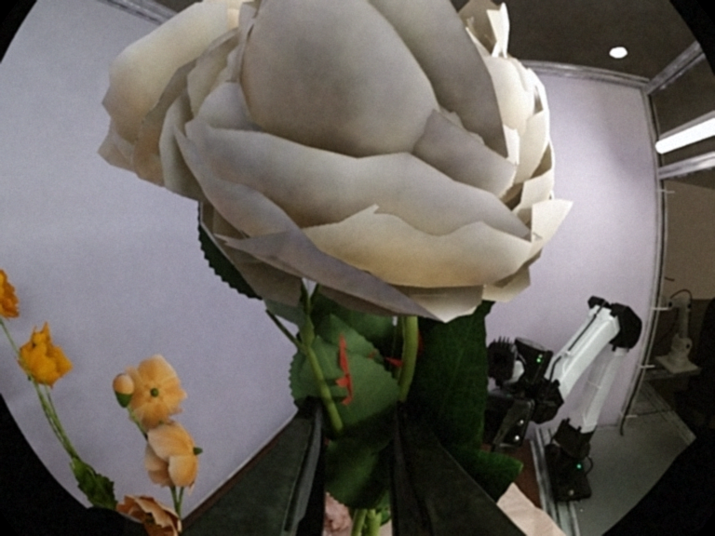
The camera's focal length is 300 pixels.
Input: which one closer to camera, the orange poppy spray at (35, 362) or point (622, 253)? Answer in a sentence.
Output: The orange poppy spray at (35, 362) is closer to the camera.
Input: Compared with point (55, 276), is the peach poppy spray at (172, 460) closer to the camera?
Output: yes
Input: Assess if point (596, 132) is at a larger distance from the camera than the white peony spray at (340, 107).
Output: yes
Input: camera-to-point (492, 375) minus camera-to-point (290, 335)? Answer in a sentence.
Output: My estimate is 24.2 cm.
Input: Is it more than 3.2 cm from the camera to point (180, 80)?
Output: yes
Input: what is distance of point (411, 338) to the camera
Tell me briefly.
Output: Approximately 7.8 cm.
